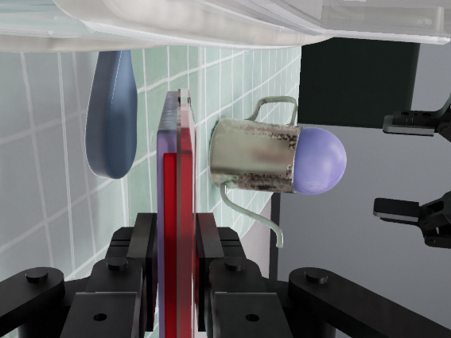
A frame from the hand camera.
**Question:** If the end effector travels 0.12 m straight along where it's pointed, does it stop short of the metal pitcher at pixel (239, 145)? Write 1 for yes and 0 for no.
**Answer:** 1

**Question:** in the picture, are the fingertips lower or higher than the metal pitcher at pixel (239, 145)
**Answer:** Lower.

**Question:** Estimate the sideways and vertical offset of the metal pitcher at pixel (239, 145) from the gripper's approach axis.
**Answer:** Right 0.060 m; down 0.030 m.

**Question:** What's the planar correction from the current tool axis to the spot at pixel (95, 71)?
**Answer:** Left 0.040 m; up 0.049 m.

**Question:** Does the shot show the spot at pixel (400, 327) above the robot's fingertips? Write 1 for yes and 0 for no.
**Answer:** 0.

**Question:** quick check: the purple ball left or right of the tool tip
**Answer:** Right.

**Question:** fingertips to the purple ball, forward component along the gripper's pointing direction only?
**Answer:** 0.272 m.

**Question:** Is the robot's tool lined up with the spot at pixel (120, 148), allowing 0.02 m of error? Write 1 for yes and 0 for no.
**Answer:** 0

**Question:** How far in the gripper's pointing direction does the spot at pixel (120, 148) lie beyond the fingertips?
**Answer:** 0.100 m.

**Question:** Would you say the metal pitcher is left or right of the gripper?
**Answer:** Right.

